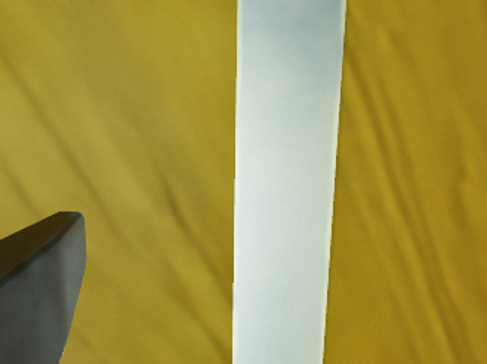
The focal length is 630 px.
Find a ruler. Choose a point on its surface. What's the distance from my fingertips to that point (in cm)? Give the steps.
Where the fingertips would meet: pixel (295, 247), depth ≈ 10.8 cm
Ruler: pixel (277, 216), depth ≈ 17.1 cm
Forward = object depth - fingertip depth = 17.1 - 10.8 = 6.3 cm
Right of the fingertips ≈ 0.3 cm
Down from the fingertips ≈ 0.7 cm
Straight-line distance = √(forward² + right² + down²) = √(6.3² + 0.3² + 0.7²) = 6.3 cm
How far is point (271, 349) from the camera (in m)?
0.184
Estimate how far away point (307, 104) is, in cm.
16.1
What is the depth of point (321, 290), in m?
0.177
